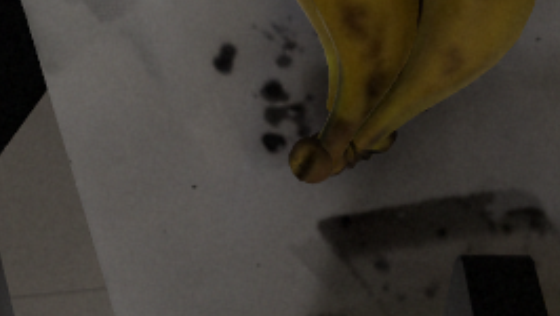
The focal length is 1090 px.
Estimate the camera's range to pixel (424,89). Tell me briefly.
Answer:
Looks like 37.6 cm.
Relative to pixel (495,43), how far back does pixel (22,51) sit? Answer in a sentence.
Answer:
Pixel (22,51) is 51.8 cm farther back.
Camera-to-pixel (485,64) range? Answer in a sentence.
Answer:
The depth is 36.5 cm.
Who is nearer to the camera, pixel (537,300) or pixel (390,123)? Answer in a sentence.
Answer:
Pixel (537,300) is closer.
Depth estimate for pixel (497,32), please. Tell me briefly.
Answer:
About 35.1 cm from the camera.
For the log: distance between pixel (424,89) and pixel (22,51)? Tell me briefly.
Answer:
Roughly 56.5 cm.
